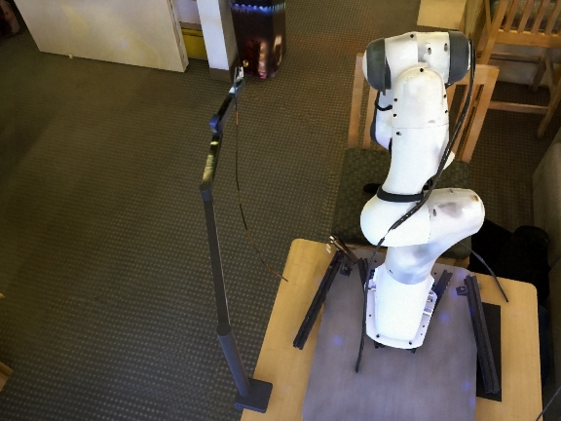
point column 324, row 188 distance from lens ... 8.7 feet
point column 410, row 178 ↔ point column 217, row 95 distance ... 7.8 feet
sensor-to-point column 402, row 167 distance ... 3.1 feet
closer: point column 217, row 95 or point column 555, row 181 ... Point column 555, row 181
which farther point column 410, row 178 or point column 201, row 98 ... Point column 201, row 98
